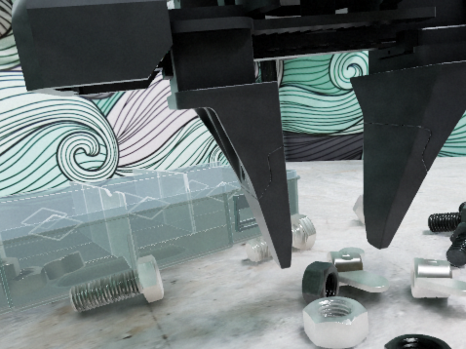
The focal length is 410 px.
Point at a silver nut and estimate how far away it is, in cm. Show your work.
Position in the image: (346, 330)
Edge pixels: (304, 322), (368, 322)
Size in the image = 368 - 304 = 64 px
True size ≈ 2.6 cm
Depth = focal length * true size / size in the image = 410 * 2.6 / 64 = 16.7 cm
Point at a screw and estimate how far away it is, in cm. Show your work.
Position in the image: (153, 290)
Edge pixels: (70, 300), (160, 275)
Size in the image = sqrt((160 - 70)^2 + (300 - 275)^2) = 93 px
True size ≈ 5.1 cm
Depth = focal length * true size / size in the image = 410 * 5.1 / 93 = 22.5 cm
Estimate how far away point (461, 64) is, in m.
0.13
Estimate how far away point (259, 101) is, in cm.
11.7
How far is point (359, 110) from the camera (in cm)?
87.3
